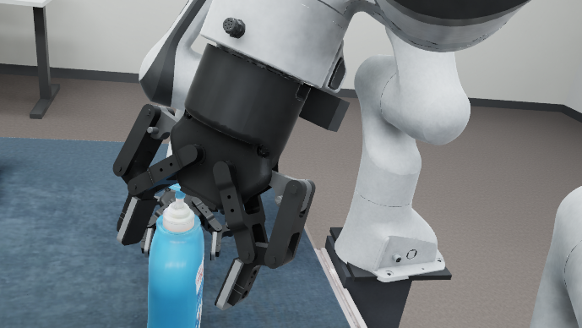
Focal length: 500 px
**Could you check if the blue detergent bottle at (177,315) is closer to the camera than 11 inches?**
no

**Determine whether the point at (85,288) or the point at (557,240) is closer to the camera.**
point at (557,240)

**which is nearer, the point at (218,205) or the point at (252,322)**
point at (218,205)

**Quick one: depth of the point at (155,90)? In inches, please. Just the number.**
29.8

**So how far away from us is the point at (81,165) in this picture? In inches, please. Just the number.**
47.4

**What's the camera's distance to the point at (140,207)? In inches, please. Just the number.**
14.5

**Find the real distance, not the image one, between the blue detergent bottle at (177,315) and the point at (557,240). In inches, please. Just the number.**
17.0

